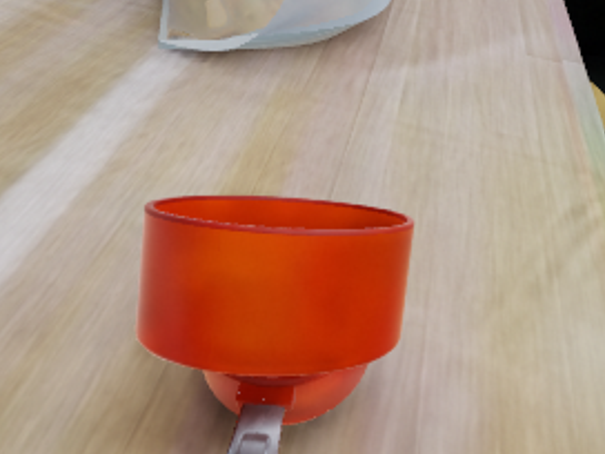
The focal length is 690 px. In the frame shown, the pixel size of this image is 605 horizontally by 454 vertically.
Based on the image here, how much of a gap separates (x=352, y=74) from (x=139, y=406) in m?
0.25

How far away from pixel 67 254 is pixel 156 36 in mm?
194

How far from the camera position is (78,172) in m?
0.33

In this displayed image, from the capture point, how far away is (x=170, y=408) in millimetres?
247

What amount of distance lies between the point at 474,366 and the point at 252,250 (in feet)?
0.43

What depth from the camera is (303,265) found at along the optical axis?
0.553ft

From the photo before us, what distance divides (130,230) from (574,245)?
20.0 cm

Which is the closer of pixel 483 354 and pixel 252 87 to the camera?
pixel 483 354

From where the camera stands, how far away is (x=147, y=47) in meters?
0.43

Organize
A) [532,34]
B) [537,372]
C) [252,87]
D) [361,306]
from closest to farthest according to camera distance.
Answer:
[361,306] < [537,372] < [252,87] < [532,34]

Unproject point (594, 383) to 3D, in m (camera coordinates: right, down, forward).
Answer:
(0.113, 0.061, 0.261)

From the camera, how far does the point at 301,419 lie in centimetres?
23.8

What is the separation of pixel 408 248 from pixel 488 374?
9.6 cm

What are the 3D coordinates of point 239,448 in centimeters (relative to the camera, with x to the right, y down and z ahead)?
(-1.4, 5.8, 20.8)

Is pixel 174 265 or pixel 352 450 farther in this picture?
pixel 352 450

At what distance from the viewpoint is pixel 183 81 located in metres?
0.40

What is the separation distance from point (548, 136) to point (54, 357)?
0.28 m

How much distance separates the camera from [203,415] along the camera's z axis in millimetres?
245

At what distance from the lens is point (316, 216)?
237 millimetres

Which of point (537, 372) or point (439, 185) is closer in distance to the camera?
point (537, 372)

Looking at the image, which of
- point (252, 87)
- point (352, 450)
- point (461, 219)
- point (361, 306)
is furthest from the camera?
point (252, 87)

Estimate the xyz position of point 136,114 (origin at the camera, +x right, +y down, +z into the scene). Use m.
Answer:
(-0.081, -0.060, 0.373)

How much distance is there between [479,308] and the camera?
287 millimetres
